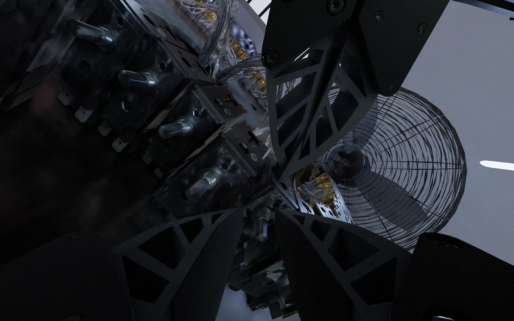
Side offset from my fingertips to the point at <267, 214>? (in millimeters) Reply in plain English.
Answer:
Maybe 5 mm to the right.
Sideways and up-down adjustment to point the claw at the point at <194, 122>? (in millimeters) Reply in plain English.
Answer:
32 mm to the left and 53 mm up to line up with the point at <194, 122>.
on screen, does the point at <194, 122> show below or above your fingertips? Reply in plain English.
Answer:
In the photo, the point at <194, 122> is above the fingertips.
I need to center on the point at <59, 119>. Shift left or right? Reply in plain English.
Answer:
Pretty sure it's left.
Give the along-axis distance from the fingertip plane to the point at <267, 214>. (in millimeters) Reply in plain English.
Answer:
6 mm.
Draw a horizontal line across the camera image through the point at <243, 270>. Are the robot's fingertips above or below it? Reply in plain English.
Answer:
The robot's fingertips appear above the point at <243, 270> in the camera image.
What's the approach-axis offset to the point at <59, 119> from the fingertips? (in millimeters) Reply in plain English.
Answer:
Roughly 10 mm.
